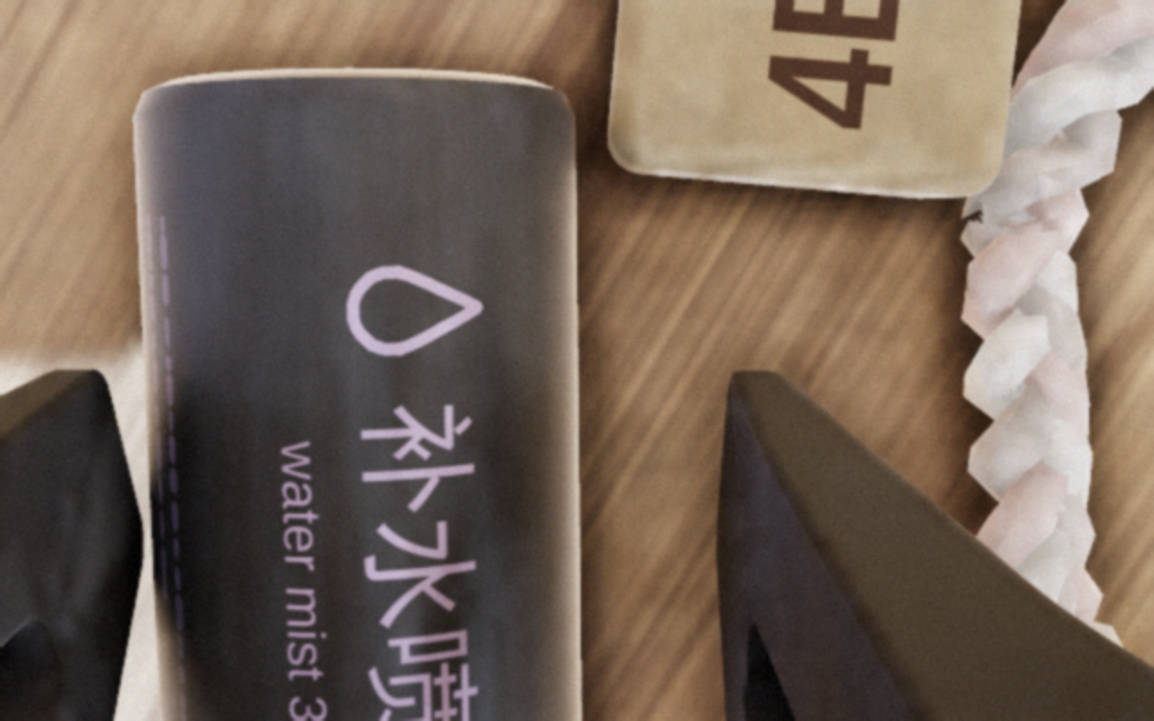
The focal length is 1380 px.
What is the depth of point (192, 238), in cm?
7.6
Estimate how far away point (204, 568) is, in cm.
7.8
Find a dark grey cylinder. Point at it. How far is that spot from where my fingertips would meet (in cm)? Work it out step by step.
Where the fingertips would meet: pixel (424, 455), depth ≈ 8.4 cm
Dark grey cylinder: pixel (404, 469), depth ≈ 7.5 cm
Forward = object depth - fingertip depth = 7.5 - 8.4 = -0.9 cm
Right of the fingertips ≈ 0.0 cm
Down from the fingertips ≈ 0.0 cm
Total distance = sqrt(forward^2 + right^2 + down^2) = sqrt((-0.9)^2 + 0.0^2 + 0.0^2) = 0.9 cm
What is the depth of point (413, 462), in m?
0.076
